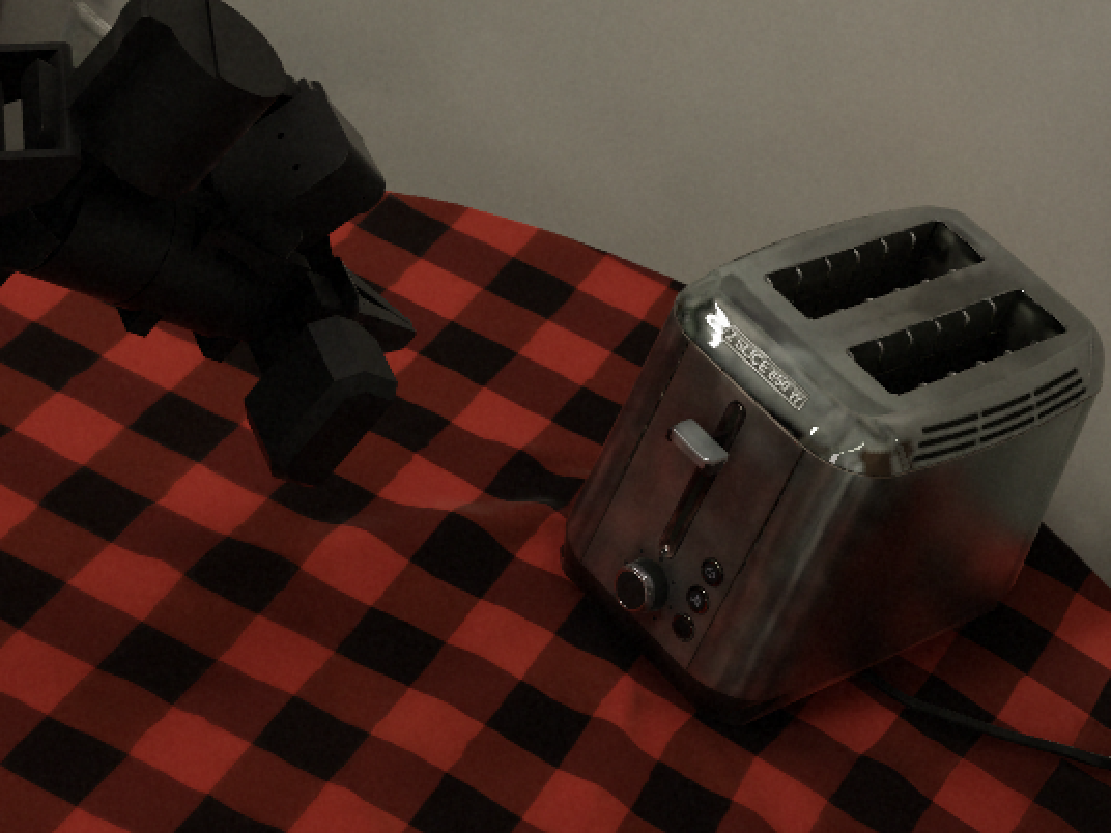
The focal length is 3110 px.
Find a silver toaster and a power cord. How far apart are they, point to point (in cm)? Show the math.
Silver toaster: at (788, 479), depth ≈ 145.6 cm
Power cord: at (954, 715), depth ≈ 157.2 cm
Gap across the image ≈ 16.3 cm
Depth gap = 157.2 − 145.6 = 11.6 cm
Distance = √(gap across the image² + depth gap²) = √(16.3² + 11.6²) = 20.0 cm
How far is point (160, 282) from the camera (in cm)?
123.8
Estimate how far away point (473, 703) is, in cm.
149.1
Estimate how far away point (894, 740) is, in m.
1.55
